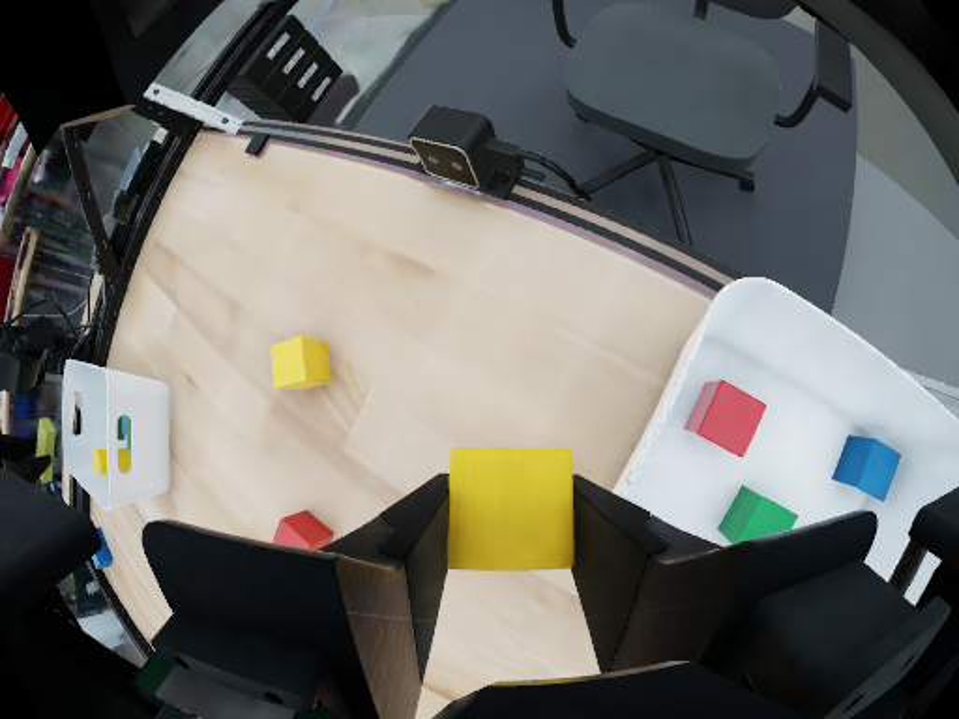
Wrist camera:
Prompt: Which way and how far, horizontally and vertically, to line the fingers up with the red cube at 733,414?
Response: 117 mm right, then 1 mm up

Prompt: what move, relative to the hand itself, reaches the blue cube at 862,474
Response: 205 mm right, then 31 mm down, then 28 mm forward

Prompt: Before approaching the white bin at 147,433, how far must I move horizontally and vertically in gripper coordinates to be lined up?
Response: 338 mm left, then 65 mm down

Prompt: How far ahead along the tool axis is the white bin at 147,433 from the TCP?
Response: ~167 mm

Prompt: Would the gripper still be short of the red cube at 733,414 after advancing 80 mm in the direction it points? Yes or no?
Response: no

